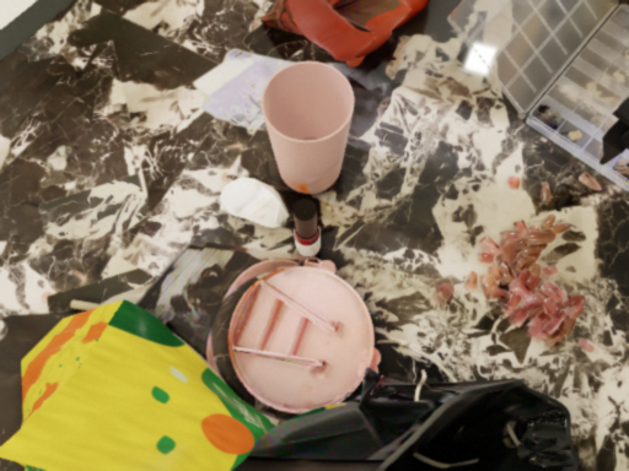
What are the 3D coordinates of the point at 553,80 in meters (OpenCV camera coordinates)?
(0.265, -0.173, 0.558)

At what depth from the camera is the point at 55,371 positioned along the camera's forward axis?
44.7 centimetres

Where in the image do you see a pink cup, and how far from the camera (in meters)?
(326, 106), 0.493 meters

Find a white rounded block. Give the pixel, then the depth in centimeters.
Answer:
[268,201], 51.4 centimeters

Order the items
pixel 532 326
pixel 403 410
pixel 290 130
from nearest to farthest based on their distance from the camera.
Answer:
pixel 403 410 < pixel 532 326 < pixel 290 130

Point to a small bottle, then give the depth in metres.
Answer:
(302, 233), 0.451 metres

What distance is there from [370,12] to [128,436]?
1.627ft

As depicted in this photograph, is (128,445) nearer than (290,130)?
Yes

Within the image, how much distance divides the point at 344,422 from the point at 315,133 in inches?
11.70

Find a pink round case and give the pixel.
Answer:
[291,358]

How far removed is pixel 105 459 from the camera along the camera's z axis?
0.408m

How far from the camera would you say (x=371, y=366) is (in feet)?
1.551

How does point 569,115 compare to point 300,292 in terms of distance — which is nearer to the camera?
point 300,292

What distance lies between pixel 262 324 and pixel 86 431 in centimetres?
17.3

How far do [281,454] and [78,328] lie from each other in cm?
22.5

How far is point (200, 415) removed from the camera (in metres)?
0.416

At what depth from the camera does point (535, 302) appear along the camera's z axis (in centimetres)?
49.2

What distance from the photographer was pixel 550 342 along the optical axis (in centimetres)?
48.3

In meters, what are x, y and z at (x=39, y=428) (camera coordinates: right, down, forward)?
(-0.229, 0.161, 0.419)

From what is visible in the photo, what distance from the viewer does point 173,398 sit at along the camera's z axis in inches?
16.62

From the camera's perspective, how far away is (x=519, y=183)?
0.534 meters
